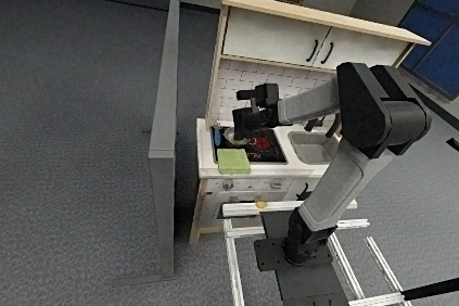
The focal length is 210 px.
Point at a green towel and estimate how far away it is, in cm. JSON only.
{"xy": [239, 157], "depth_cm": 72.4}
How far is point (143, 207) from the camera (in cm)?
120.3
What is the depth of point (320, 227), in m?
0.40
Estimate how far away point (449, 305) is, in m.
1.17
